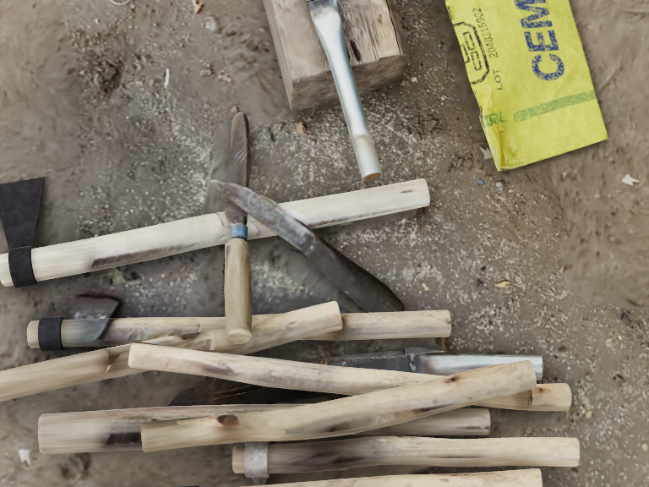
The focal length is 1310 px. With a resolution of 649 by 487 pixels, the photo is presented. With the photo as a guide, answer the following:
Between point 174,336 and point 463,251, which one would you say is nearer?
point 174,336

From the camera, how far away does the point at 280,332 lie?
5.564 ft

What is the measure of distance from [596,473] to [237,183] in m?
0.622

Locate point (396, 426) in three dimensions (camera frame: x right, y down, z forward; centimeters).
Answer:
(9.4, 23.7, 169.9)

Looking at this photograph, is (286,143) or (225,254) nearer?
(225,254)

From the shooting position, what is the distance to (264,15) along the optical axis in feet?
6.275

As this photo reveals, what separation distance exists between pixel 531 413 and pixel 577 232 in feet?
0.873

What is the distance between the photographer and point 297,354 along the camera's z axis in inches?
69.80

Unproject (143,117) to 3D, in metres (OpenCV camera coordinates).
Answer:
(-0.257, -0.178, 1.858)

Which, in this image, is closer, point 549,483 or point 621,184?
point 549,483

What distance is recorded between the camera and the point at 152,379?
176.1 centimetres

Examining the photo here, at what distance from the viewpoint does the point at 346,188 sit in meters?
1.838

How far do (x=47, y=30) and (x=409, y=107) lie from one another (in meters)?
0.534

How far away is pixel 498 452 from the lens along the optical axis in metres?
1.654

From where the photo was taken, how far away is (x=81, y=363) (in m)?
1.691

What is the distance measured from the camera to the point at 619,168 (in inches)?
73.50

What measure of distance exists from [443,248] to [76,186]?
1.702 ft
